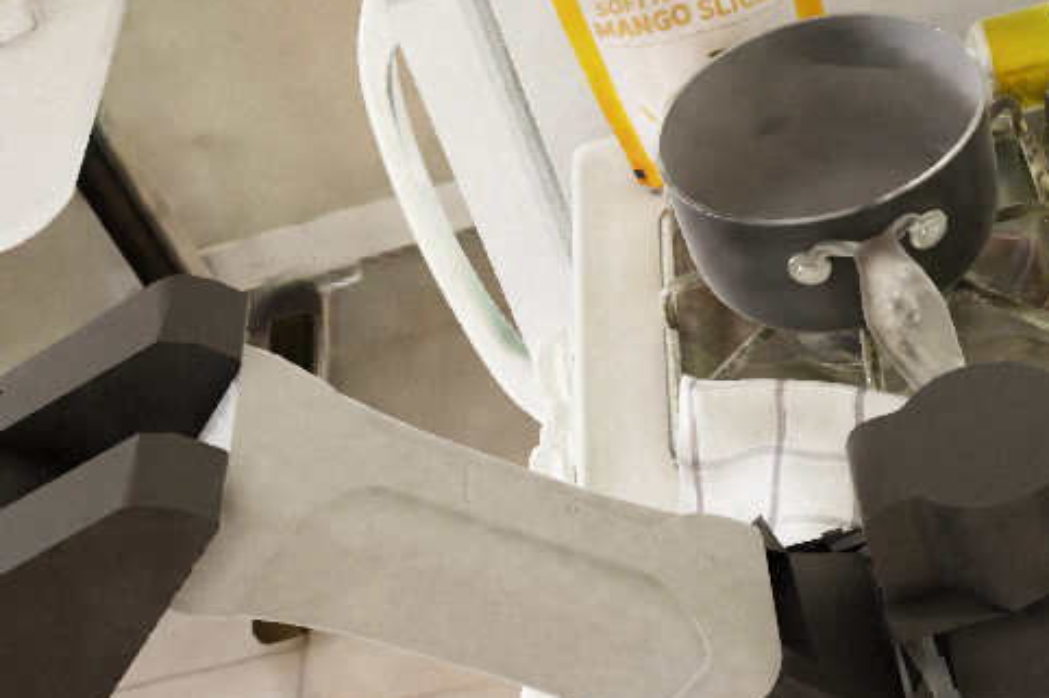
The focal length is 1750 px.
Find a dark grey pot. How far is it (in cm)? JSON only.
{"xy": [806, 166], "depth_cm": 95.9}
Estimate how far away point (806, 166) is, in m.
0.96
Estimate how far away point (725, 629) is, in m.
0.53
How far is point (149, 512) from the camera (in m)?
0.44
